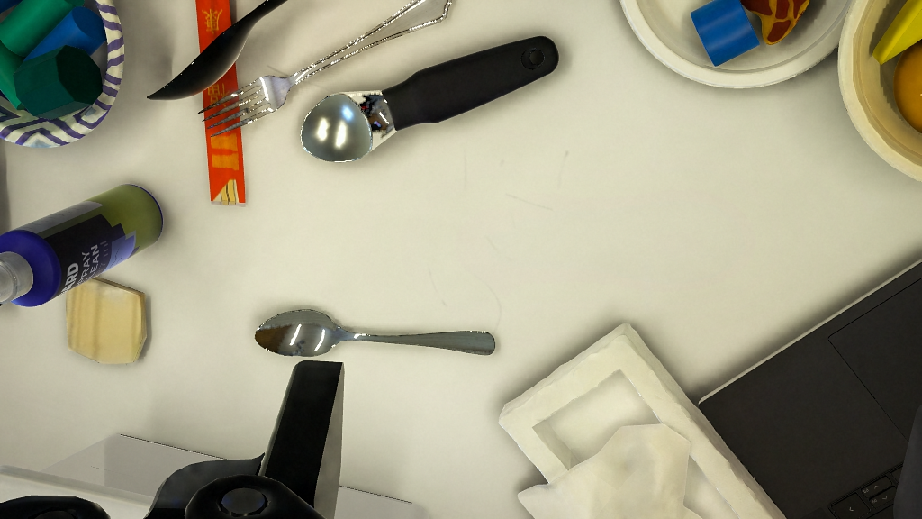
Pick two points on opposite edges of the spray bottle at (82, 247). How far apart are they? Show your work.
Real size ≈ 5.0 cm
Opposite edges: (66, 208), (94, 276)
Size in the image = √((94 - 66)² + (276 - 208)²) = 74 px
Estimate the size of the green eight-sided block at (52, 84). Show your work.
Real size ≈ 5.6 cm
Opposite edges: (18, 99), (98, 66)
Size in the image = √((98 - 18)² + (99 - 66)²) = 87 px
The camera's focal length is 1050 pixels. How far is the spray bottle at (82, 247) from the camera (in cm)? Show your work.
Distance from the camera = focal length × real size / size in the image = 1050 × 5.0 / 74 = 70.9 cm
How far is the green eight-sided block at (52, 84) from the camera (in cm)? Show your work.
Distance from the camera = focal length × real size / size in the image = 1050 × 5.6 / 87 = 67.6 cm
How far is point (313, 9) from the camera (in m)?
0.707
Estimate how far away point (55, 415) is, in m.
0.858
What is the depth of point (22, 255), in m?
0.647
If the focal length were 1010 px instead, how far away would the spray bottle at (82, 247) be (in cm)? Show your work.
Distance from the camera = focal length × real size / size in the image = 1010 × 5.0 / 74 = 68.2 cm
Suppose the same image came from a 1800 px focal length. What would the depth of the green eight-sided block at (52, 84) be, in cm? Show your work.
Distance from the camera = focal length × real size / size in the image = 1800 × 5.6 / 87 = 115.9 cm
